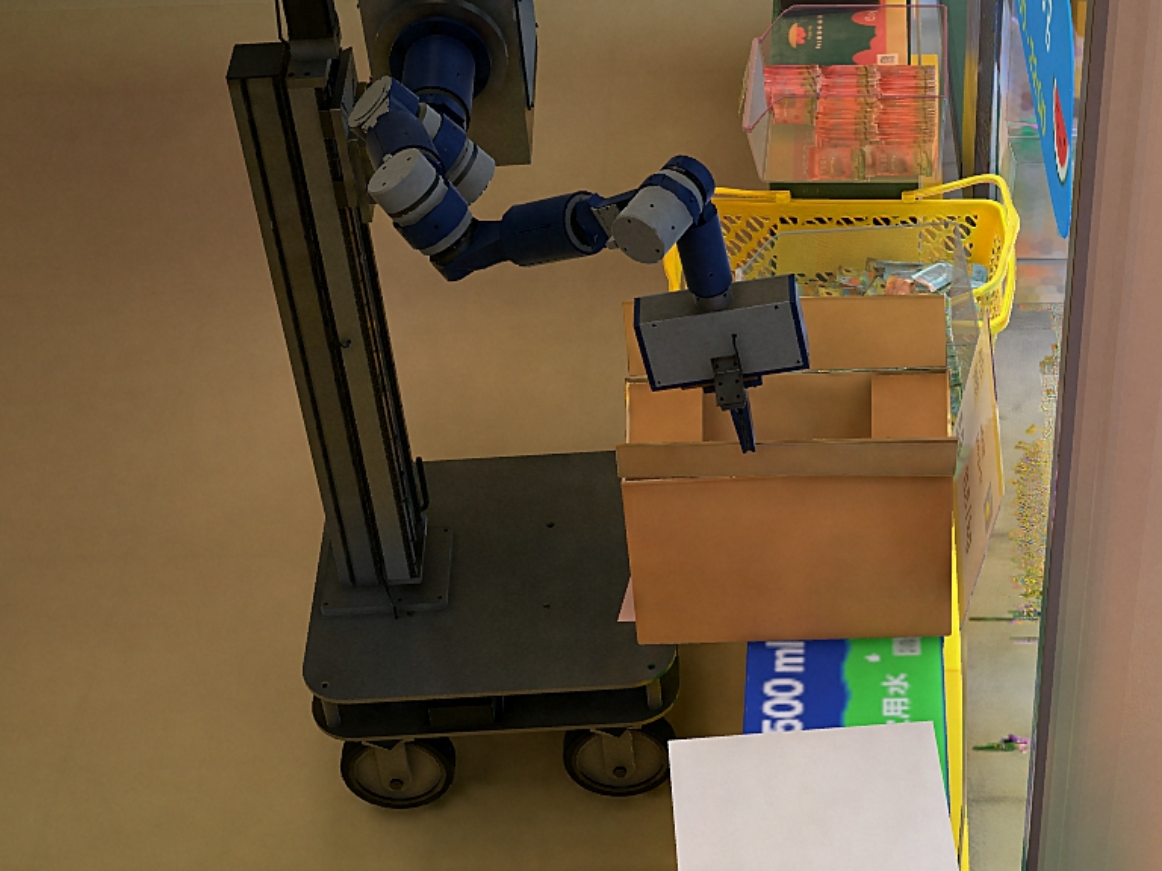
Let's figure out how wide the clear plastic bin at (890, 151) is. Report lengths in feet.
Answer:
1.0 feet
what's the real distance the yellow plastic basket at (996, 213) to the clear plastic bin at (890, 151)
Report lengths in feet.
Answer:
0.6 feet
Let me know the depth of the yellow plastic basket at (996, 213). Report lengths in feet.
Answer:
10.1 feet
